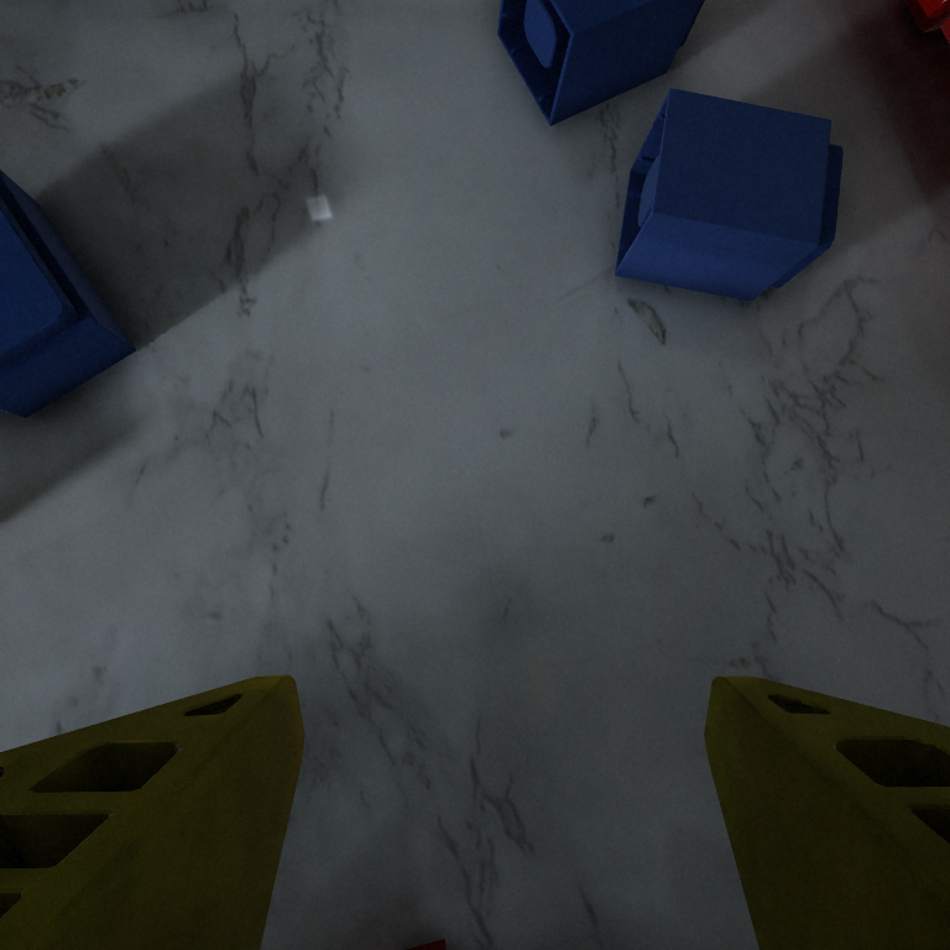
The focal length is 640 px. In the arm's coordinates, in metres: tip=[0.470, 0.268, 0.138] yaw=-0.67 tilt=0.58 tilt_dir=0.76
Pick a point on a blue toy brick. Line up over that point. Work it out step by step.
Blue toy brick: pixel (774, 205)
Going straight down, the gripper lands at: (478, 640)
Gap right in the picture ~ 0.066 m
Gap up in the picture ~ 0.097 m
Picture right, in the arm's axes = (cos(yaw), sin(yaw)) = (cos(-0.67), sin(-0.67)) = (0.784, -0.621)
Picture up, in the arm's axes = (-sin(yaw), cos(yaw)) = (0.621, 0.784)
Move = gap right * picture right + gap up * picture up = 0.066 * (0.784, -0.621) + 0.097 * (0.621, 0.784) = (0.112, 0.035) m
Target = tip + move = (0.470, 0.268) + (0.112, 0.035) = (0.582, 0.303) m
Length of the move = sqrt(0.112**2 + 0.035**2) = 0.117 m
Lined up already (within 0.02 m)? 0.117 >= 0.02, so no
